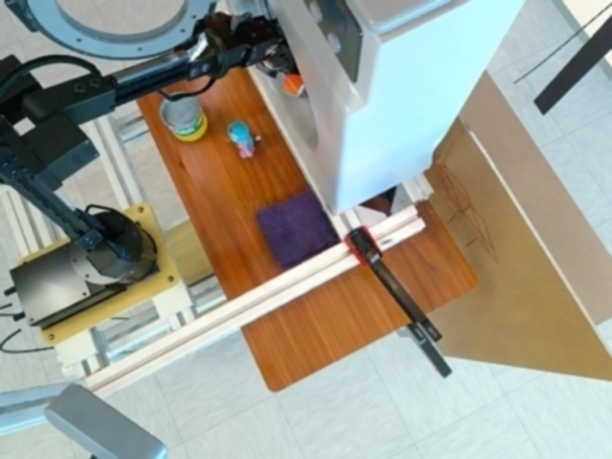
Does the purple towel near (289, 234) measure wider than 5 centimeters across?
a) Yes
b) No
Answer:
a
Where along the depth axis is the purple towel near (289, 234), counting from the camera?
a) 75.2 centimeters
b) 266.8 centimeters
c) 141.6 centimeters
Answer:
a
